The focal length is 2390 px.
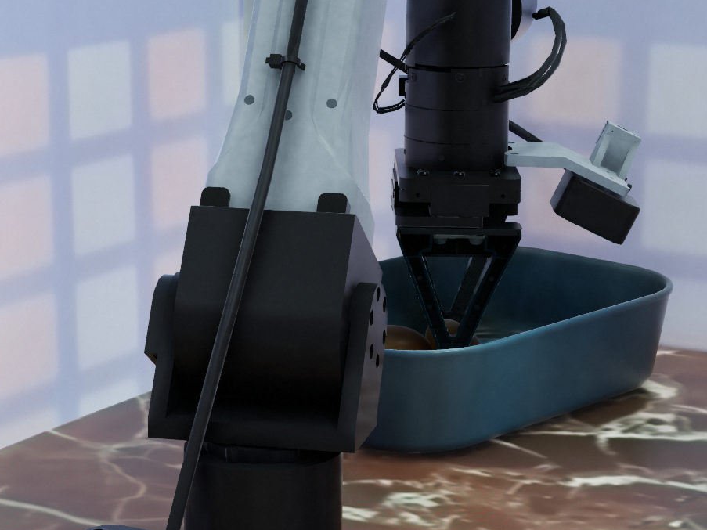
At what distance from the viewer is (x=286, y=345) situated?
908 millimetres

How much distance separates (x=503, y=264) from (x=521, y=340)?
0.094 m

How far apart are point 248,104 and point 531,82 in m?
0.353

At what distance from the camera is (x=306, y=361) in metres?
0.908

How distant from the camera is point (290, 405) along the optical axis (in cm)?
93.5

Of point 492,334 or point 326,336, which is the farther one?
point 492,334

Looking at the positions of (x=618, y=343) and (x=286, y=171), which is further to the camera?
(x=618, y=343)

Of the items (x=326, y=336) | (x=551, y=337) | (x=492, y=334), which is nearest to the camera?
(x=326, y=336)

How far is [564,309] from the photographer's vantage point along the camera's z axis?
4.533ft

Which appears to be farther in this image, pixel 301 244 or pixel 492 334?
pixel 492 334

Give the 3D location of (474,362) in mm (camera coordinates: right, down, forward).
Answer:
(59, 48, 1175)

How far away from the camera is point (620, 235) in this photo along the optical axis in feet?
4.223

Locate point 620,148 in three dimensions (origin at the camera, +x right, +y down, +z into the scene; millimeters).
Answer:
(148, -64, 1319)

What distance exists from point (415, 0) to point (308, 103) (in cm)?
34.7

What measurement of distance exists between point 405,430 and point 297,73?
283mm

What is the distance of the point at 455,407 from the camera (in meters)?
1.179

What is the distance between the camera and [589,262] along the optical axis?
1.370 meters

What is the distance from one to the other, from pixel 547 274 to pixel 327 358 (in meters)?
0.500

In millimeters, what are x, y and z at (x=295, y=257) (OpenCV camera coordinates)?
(-22, -3, 914)

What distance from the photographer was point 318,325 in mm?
904

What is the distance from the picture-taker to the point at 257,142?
3.084 ft

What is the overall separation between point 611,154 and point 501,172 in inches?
2.96

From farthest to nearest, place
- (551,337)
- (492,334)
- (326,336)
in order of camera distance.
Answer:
(492,334) → (551,337) → (326,336)
